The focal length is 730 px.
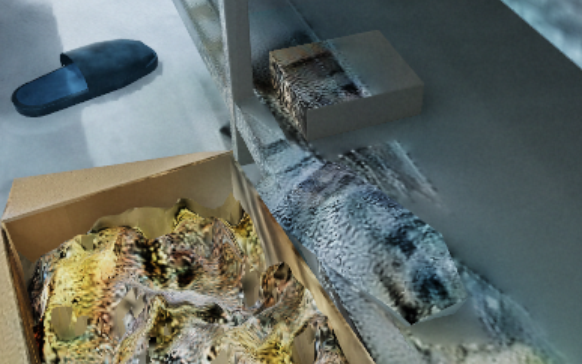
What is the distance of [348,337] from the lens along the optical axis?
2.159ft

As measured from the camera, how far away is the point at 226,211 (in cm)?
87.4

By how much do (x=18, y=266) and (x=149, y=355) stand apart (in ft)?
0.648

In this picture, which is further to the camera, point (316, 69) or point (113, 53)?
point (113, 53)

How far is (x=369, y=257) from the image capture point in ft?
2.431

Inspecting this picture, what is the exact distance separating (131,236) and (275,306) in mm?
174

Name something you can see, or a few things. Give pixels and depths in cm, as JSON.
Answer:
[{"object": "small carton", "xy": [346, 65], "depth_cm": 94.8}, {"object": "slipper", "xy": [84, 74], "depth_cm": 116.5}]

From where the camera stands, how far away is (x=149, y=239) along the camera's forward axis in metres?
0.785

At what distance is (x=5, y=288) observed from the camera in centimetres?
69.8

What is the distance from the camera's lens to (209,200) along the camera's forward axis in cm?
86.8

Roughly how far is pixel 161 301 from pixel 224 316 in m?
0.062

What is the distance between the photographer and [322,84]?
0.917m

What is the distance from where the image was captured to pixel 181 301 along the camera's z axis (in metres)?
0.723

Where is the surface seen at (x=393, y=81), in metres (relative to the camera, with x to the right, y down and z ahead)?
(0.128, -0.126, 0.919)

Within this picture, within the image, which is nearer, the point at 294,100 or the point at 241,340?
the point at 241,340

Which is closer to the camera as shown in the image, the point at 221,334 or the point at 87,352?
the point at 221,334

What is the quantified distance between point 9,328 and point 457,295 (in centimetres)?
41.1

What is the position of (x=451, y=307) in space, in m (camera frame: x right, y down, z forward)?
(0.153, 0.119, 0.691)
